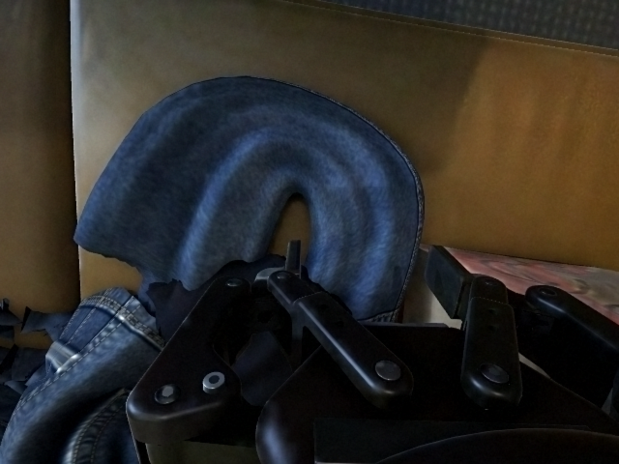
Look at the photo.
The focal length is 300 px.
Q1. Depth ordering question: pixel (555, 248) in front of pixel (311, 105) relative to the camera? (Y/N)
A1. N

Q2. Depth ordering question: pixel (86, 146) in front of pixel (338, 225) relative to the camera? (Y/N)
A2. N

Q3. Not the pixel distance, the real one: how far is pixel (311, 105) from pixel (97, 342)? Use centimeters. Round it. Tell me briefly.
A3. 25 cm or so.

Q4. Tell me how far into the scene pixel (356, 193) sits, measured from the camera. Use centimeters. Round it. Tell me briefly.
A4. Roughly 22 cm.

